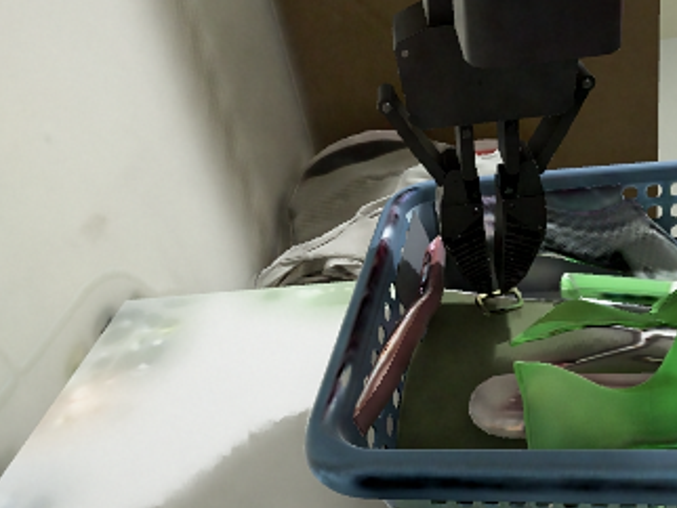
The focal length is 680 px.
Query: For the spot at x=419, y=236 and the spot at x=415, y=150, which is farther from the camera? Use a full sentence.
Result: Ranking the spot at x=419, y=236 and the spot at x=415, y=150 by depth, the farther comes out as the spot at x=419, y=236.
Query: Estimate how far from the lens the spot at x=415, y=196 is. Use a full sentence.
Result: The camera is separated from the spot at x=415, y=196 by 16.2 inches.
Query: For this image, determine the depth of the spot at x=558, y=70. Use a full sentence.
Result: The picture puts the spot at x=558, y=70 at a depth of 11.4 inches.
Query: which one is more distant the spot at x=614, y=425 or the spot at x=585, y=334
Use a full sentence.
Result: Of the spot at x=614, y=425 and the spot at x=585, y=334, the one farther from the camera is the spot at x=585, y=334.
